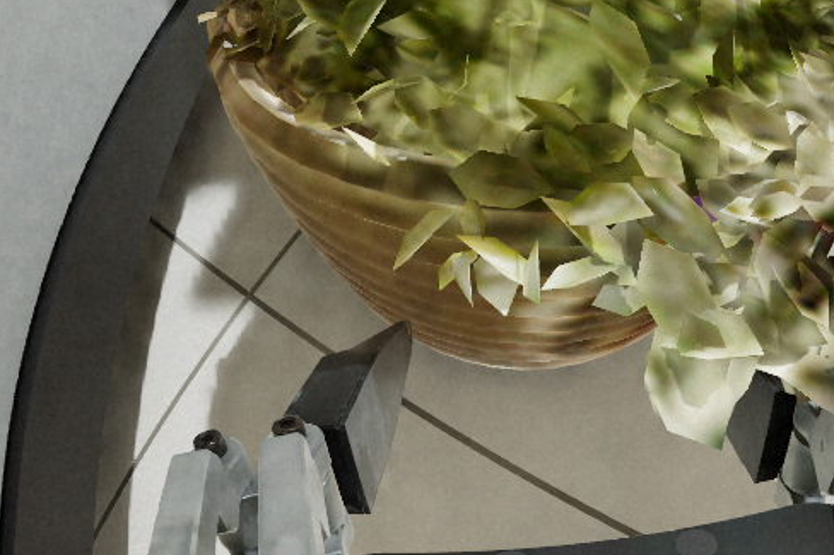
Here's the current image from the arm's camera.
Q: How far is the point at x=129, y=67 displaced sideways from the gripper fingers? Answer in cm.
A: left by 18 centimetres
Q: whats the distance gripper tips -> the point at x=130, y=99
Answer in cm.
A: approx. 20 centimetres
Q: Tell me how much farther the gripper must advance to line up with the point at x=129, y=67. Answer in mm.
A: approx. 68 millimetres
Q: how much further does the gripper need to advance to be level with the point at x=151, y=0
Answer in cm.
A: approx. 9 centimetres
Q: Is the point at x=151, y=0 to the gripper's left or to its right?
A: left
